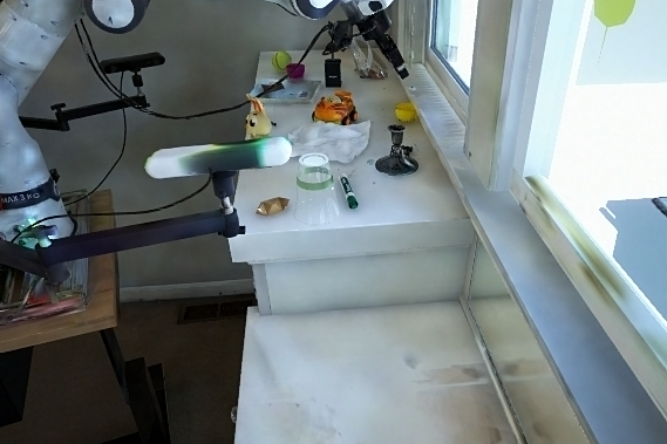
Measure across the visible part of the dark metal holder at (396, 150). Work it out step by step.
True size ≈ 10.8 cm
Opposite edges: (396, 124), (396, 175)
Size in pixels = 175 − 124 = 51 px
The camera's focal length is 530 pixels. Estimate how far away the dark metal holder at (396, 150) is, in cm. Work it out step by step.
Depth = focal length × true size ÷ size in pixels = 530 × 10.8 ÷ 51 = 112.2 cm
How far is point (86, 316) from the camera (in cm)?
107.6
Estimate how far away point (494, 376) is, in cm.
93.1
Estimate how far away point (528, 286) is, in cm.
70.7
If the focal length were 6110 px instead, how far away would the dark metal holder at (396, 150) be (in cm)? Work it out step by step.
Depth = focal length × true size ÷ size in pixels = 6110 × 10.8 ÷ 51 = 1293.9 cm
